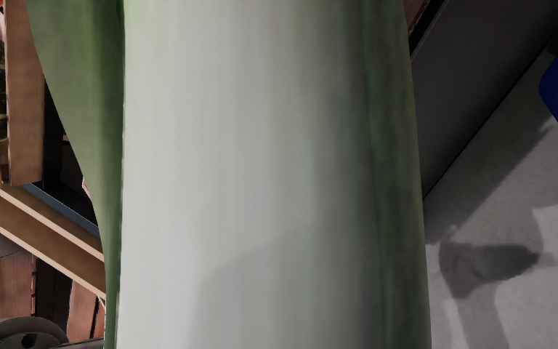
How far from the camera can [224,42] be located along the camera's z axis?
6.3 cm

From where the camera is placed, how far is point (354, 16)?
2.69 inches

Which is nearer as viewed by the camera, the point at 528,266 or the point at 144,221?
the point at 144,221

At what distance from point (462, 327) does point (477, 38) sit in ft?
1.710

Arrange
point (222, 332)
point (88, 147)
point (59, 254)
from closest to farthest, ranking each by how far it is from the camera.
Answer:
point (222, 332) → point (88, 147) → point (59, 254)

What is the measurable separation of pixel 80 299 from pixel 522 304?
2.931ft

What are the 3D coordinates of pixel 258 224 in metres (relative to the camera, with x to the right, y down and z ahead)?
(-0.003, 0.008, 0.055)

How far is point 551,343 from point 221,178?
2.254 feet

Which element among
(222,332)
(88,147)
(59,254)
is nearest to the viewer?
(222,332)

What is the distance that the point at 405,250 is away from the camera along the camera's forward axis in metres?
0.062

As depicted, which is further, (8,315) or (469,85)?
(8,315)

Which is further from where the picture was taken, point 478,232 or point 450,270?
point 450,270

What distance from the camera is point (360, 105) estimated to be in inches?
2.50

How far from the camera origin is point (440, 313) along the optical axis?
69.1 centimetres

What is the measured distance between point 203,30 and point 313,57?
22mm

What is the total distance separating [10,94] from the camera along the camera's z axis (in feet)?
1.607

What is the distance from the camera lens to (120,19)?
10.0 centimetres

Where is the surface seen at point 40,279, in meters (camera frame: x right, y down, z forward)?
(-0.494, 0.217, 0.704)

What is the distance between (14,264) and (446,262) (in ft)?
2.735

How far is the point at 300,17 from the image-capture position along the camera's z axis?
2.53 inches

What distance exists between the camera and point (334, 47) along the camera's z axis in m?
0.064

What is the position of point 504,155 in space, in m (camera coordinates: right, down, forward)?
(0.409, -0.035, 0.616)
